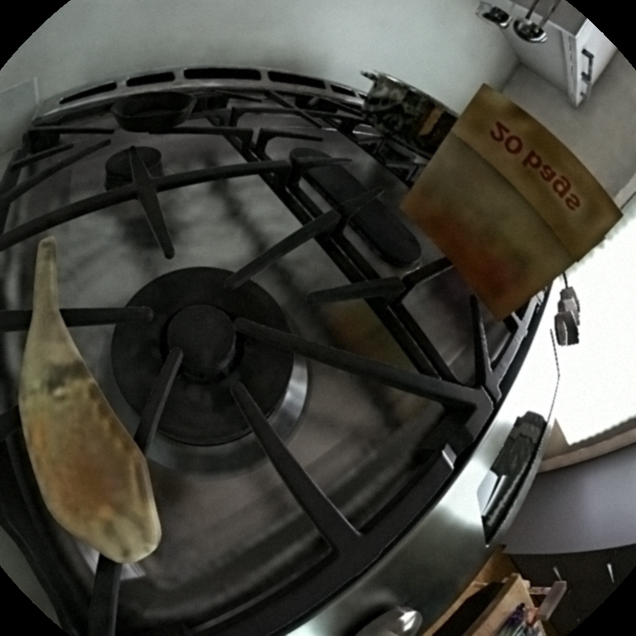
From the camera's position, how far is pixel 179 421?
0.12 meters

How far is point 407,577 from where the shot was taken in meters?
0.10

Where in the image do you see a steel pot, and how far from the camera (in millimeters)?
[416,125], 333 millimeters

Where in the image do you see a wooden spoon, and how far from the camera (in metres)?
(68, 434), 0.068 metres

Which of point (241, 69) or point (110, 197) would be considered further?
point (241, 69)

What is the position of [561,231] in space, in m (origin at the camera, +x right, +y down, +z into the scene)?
(0.170, -0.060, 0.134)

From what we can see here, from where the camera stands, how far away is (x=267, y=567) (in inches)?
3.96

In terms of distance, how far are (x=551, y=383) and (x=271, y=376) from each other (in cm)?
37.4

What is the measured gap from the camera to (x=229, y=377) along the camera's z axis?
0.488 ft

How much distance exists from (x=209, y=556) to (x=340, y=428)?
0.426 ft

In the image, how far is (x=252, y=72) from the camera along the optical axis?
1.084 feet

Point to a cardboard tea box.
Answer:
(489, 217)

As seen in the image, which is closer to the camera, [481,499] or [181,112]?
[481,499]

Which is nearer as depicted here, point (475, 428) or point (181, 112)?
point (475, 428)

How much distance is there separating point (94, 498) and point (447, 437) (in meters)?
0.18

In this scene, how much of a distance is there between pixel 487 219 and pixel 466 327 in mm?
159

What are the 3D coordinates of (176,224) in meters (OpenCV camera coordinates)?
(-0.139, -0.092, 0.239)

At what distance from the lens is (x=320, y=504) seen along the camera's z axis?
98 mm

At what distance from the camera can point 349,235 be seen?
296 mm

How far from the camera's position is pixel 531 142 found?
0.12m
